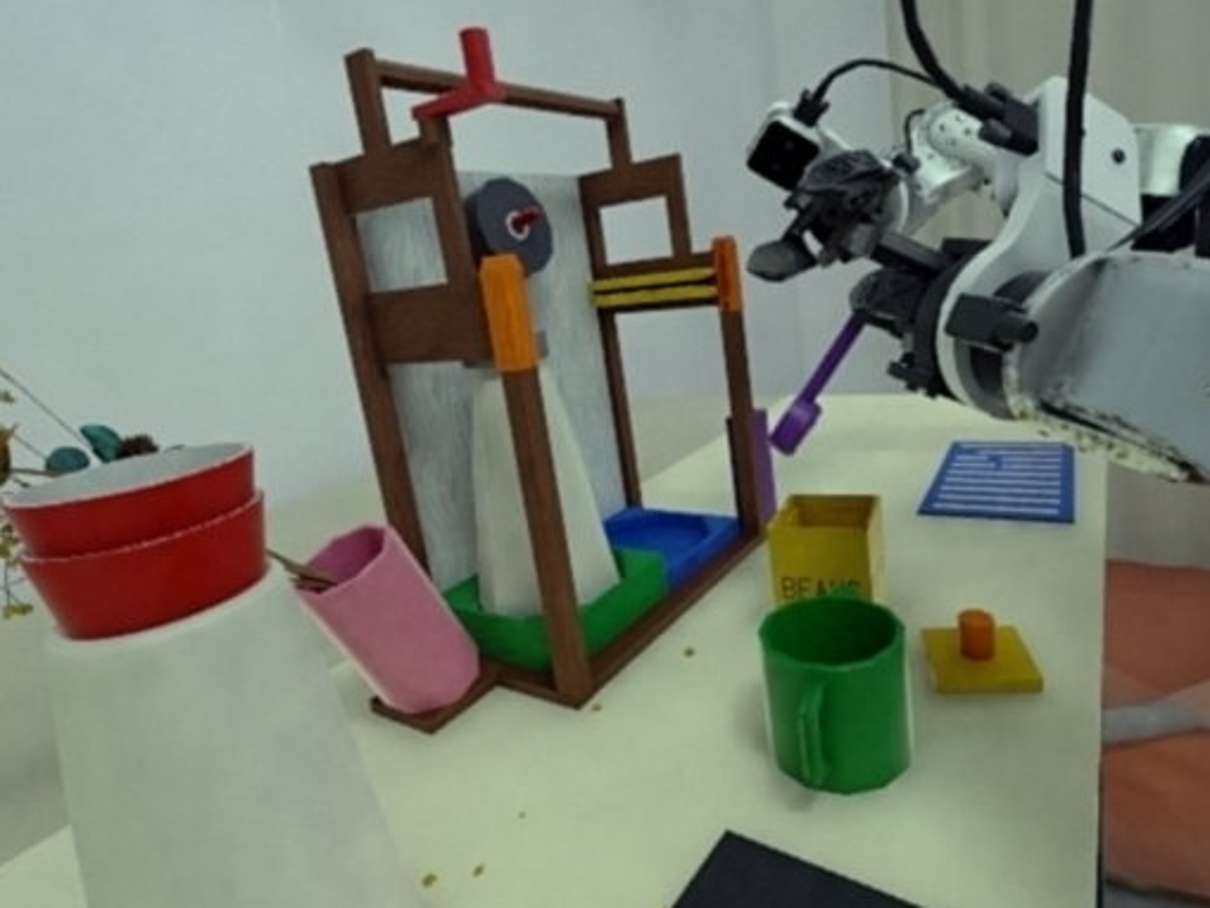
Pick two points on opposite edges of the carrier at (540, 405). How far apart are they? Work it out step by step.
Physical size ≈ 35.2 cm
Edges: (529, 696), (552, 90)
Apparent size = √((552 − 529)² + (696 − 90)²) = 606 px
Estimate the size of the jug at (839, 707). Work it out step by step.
Physical size ≈ 7.9 cm
Edges: (826, 594), (849, 795)
Apparent size = √((849 − 826)² + (795 − 594)²) = 202 px
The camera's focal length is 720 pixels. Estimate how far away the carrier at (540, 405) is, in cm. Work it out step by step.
Depth = focal length × physical size ÷ apparent size = 720 × 35.2 ÷ 606 = 41.8 cm
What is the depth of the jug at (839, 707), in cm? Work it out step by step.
Depth = focal length × physical size ÷ apparent size = 720 × 7.9 ÷ 202 = 28.2 cm
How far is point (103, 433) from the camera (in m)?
0.29
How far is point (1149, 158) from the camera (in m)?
0.47
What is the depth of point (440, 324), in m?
0.35
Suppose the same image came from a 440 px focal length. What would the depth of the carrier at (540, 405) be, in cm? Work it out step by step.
Depth = focal length × physical size ÷ apparent size = 440 × 35.2 ÷ 606 = 25.6 cm
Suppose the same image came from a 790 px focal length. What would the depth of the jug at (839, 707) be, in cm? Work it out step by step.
Depth = focal length × physical size ÷ apparent size = 790 × 7.9 ÷ 202 = 30.9 cm
